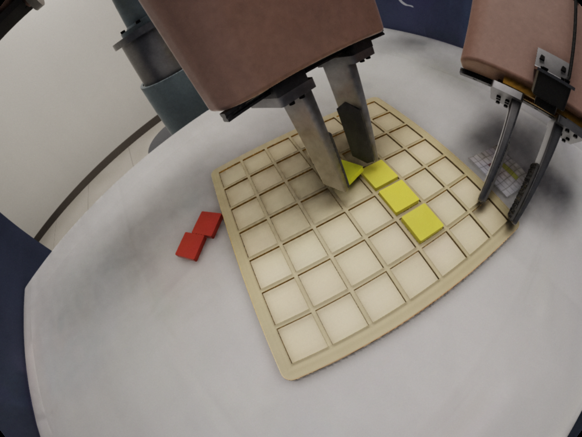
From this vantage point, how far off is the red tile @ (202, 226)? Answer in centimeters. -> Roughly 22.6 centimeters from the viewpoint.
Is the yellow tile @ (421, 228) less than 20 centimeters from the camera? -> Yep
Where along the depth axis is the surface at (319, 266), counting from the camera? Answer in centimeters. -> The depth is 17.8 centimeters.
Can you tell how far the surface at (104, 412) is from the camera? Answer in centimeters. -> Roughly 14.0 centimeters from the viewpoint.
